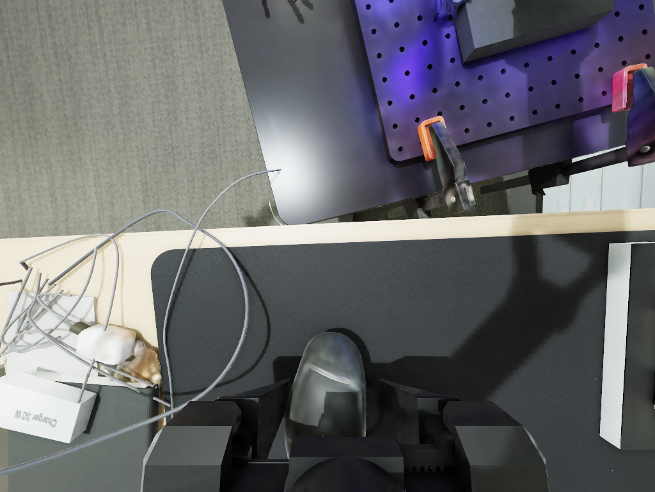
Taking depth into account, the white charger box seen at x=33, y=395 and the long thin cable seen at x=4, y=471 are 12.8 centimetres apart.
Seen from the camera, the spot at x=103, y=25 lies at a depth of 89.8 centimetres.
The depth of the long thin cable seen at x=4, y=471 is 11.3 centimetres.
In this image, the depth of the white charger box seen at x=33, y=395 is roughly 19.0 centimetres.
